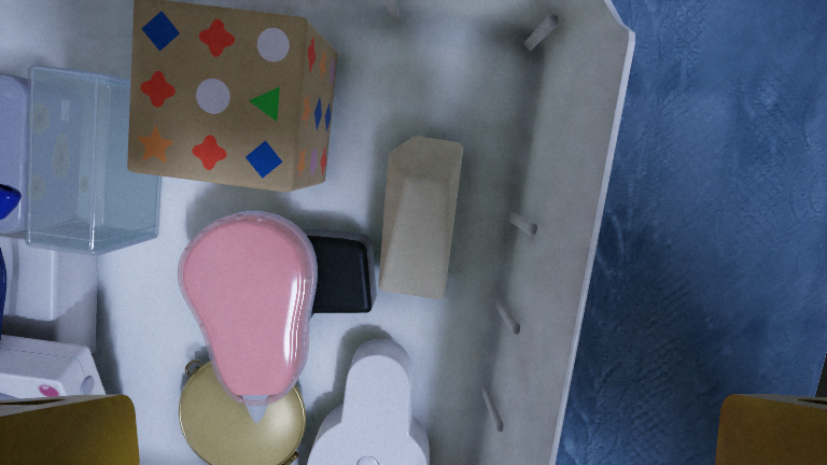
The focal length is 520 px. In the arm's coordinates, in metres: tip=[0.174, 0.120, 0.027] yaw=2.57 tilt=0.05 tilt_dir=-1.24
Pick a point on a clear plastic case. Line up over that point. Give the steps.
Clear plastic case: at (68, 209)
Where the gripper would land: (429, 265)
Offset right in the picture ~ -0.129 m
Offset up in the picture ~ 0.023 m
Picture right, in the arm's axes = (cos(yaw), sin(yaw)) = (cos(2.57), sin(2.57)) = (-0.841, 0.541)
Picture up, in the arm's axes = (-sin(yaw), cos(yaw)) = (-0.541, -0.841)
Move = offset right * picture right + offset up * picture up = -0.129 * (-0.841, 0.541) + 0.023 * (-0.541, -0.841) = (0.096, -0.089) m
Goal = tip + move = (0.174, 0.120) + (0.096, -0.089) = (0.270, 0.031) m
Length of the move = sqrt(0.096**2 + (-0.089)**2) = 0.131 m
Lined up to begin with (within 0.02 m)? 0.131 >= 0.02, so no
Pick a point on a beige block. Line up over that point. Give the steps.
Beige block: at (429, 197)
Where the gripper would land: (429, 265)
Offset right in the picture ~ 0.001 m
Offset up in the picture ~ 0.027 m
Picture right, in the arm's axes = (cos(yaw), sin(yaw)) = (cos(2.57), sin(2.57)) = (-0.841, 0.541)
Picture up, in the arm's axes = (-sin(yaw), cos(yaw)) = (-0.541, -0.841)
Move = offset right * picture right + offset up * picture up = 0.001 * (-0.841, 0.541) + 0.027 * (-0.541, -0.841) = (-0.015, -0.022) m
Goal = tip + move = (0.174, 0.120) + (-0.015, -0.022) = (0.159, 0.098) m
Length of the move = sqrt((-0.015)**2 + (-0.022)**2) = 0.027 m
Lined up to begin with (within 0.02 m)? 0.027 >= 0.02, so no
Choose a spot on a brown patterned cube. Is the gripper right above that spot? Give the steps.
Brown patterned cube: at (236, 121)
Where the gripper would land: (429, 265)
Offset right in the picture ~ -0.062 m
Offset up in the picture ~ 0.053 m
Picture right, in the arm's axes = (cos(yaw), sin(yaw)) = (cos(2.57), sin(2.57)) = (-0.841, 0.541)
Picture up, in the arm's axes = (-sin(yaw), cos(yaw)) = (-0.541, -0.841)
Move = offset right * picture right + offset up * picture up = -0.062 * (-0.841, 0.541) + 0.053 * (-0.541, -0.841) = (0.023, -0.078) m
Goal = tip + move = (0.174, 0.120) + (0.023, -0.078) = (0.197, 0.042) m
Length of the move = sqrt(0.023**2 + (-0.078)**2) = 0.081 m
Lined up (within 0.02 m)? 0.081 >= 0.02, so no
